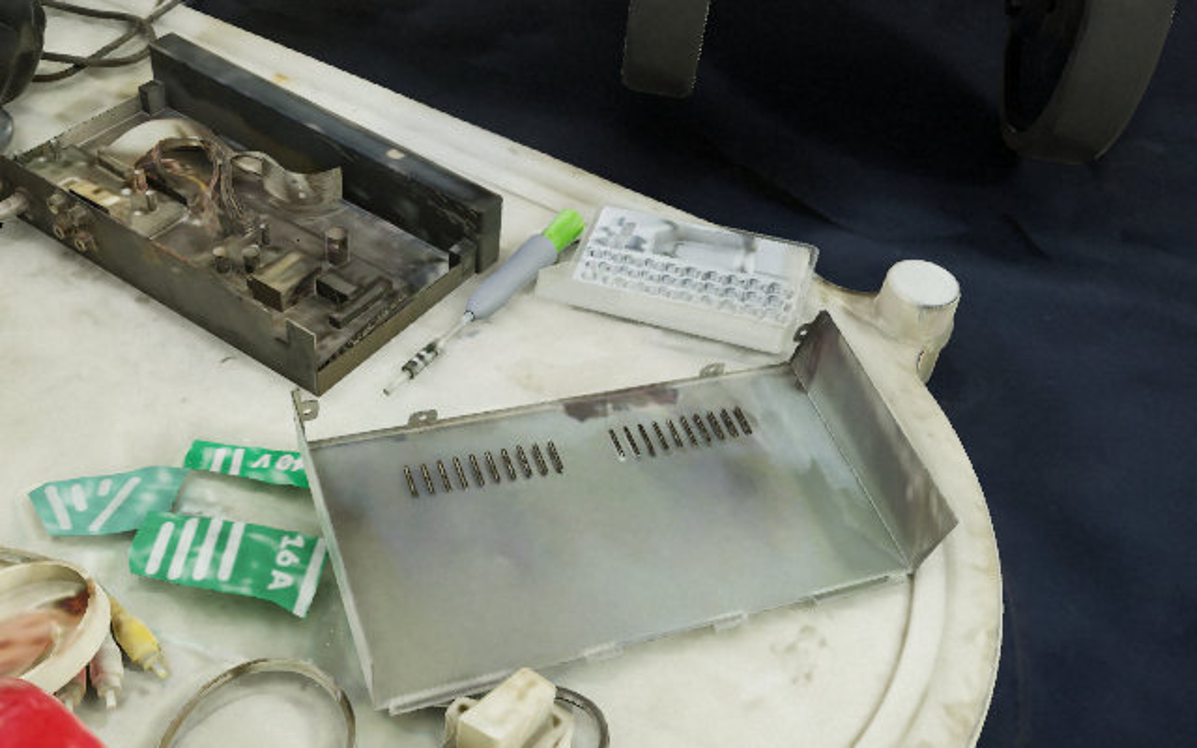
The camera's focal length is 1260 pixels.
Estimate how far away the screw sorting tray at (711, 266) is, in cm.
67.1
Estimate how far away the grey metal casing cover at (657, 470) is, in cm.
54.7
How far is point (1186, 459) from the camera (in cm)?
66.7
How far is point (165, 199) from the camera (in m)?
0.67
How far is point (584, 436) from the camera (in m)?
0.56
